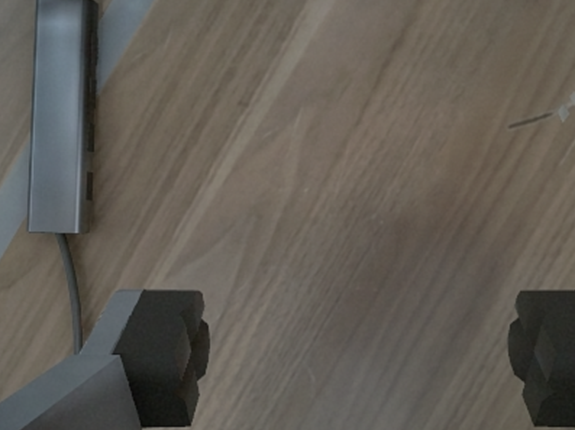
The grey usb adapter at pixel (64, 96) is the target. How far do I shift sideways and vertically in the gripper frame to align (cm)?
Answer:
13.1 cm to the left, 1.2 cm down
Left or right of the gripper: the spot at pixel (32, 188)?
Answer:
left
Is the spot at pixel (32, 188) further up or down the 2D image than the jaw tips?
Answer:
up
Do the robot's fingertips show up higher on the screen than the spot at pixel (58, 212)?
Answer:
no
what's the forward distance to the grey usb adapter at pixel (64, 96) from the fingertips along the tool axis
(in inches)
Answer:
6.2 in
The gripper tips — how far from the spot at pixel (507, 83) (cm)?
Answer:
18.6 cm
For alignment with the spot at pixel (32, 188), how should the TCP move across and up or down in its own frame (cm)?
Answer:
14.5 cm to the left, 4.9 cm down
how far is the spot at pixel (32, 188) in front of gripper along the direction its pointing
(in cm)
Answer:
13.4 cm
